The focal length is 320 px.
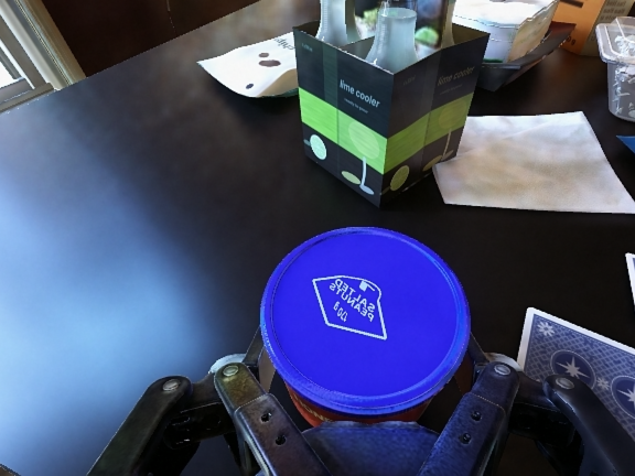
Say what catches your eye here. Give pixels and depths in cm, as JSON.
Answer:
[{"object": "paper napkin", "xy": [556, 149], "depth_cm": 30.4}]

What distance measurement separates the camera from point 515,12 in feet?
1.25

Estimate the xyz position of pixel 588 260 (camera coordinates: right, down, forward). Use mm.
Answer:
(202, 17, 220)

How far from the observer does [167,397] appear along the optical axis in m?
0.11

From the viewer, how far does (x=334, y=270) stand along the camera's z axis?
0.15 metres

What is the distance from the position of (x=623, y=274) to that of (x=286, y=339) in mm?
246

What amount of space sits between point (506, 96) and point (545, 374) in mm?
370

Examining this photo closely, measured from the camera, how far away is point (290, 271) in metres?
0.15

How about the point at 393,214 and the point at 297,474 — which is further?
the point at 393,214

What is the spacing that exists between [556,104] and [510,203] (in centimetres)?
23.1

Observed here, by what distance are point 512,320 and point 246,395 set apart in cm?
17.2

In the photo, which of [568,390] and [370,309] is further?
[370,309]

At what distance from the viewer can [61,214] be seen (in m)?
0.29

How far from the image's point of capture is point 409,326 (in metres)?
0.13

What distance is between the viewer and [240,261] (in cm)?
24.5

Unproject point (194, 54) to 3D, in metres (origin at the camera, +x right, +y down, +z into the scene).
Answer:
(-0.192, -0.293, 0.542)

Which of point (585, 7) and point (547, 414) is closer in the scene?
point (547, 414)

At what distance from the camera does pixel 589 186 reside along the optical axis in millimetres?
268
